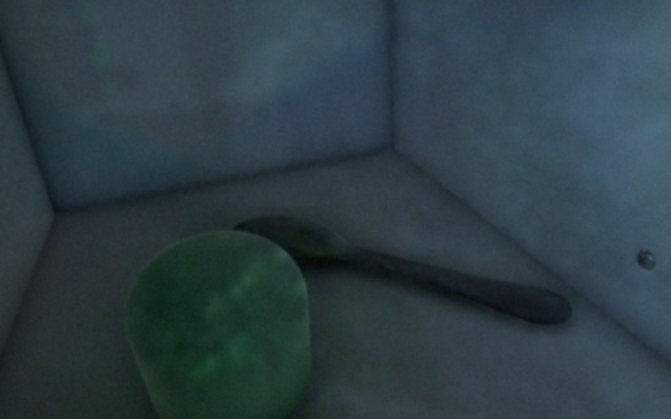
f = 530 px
checking depth order, the green cylinder at (x=226, y=335) or point (x=466, y=388) nearer the camera? Use a full sentence.
For the green cylinder at (x=226, y=335) versus point (x=466, y=388), closer to the camera is the green cylinder at (x=226, y=335).
Camera-to-point (x=125, y=209) range in m? Use a full sentence.
Point (x=125, y=209) has a depth from the camera of 0.323 metres.
What's the range from the camera to the spoon at (x=304, y=242) in m? Use a full sentence.
Measured from the camera, the spoon at (x=304, y=242) is 0.269 metres away.
Can you measure the green cylinder at (x=226, y=335) to point (x=466, y=388) in m? Use a full sentence.
The real-world distance between the green cylinder at (x=226, y=335) and point (x=466, y=388) is approximately 0.085 metres.
If I'm looking through this camera, how far away is point (x=459, y=377) in m? Use a full sentence.
Point (x=459, y=377) is at a depth of 0.190 metres.
How far back from the lens is point (x=553, y=407) in m? Use a full sentence.
Seen from the camera, point (x=553, y=407) lies at a depth of 0.178 metres.
Report the depth value at point (x=409, y=40). Answer in m. Use a full sentence.
From the lens, point (x=409, y=40) is about 0.326 metres away.
